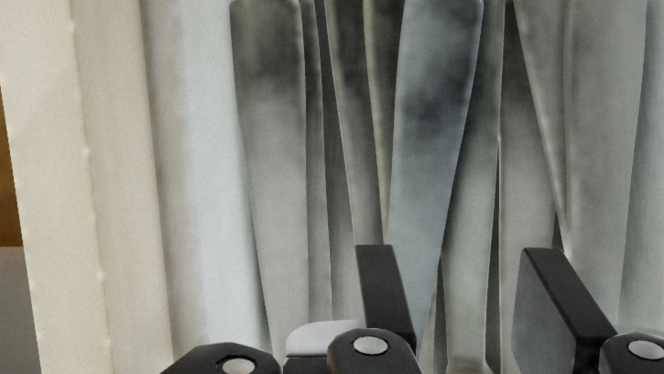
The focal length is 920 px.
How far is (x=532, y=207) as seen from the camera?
0.756 ft

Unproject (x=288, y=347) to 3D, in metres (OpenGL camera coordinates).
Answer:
(-0.006, -0.023, -0.135)

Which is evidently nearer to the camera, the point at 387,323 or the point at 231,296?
the point at 387,323

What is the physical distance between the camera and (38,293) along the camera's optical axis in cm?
14.8

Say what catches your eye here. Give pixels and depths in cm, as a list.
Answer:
- table knife (599, 224): 22.5 cm

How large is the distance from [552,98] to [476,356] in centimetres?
7.0

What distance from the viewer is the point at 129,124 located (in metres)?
0.166

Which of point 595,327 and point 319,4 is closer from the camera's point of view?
point 595,327

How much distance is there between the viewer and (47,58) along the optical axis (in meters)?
0.137

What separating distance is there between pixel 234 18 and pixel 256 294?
0.073 metres

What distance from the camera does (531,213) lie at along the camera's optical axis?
23.1cm

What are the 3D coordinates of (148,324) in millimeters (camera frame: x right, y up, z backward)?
(-35, -27, -177)

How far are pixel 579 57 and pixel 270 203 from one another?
0.079 m

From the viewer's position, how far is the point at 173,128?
0.182 metres

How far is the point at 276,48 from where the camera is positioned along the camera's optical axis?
21.3 centimetres

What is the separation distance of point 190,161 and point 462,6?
0.071 meters

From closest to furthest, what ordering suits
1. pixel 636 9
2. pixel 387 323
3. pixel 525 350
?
pixel 387 323 → pixel 525 350 → pixel 636 9

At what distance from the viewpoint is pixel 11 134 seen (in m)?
0.141
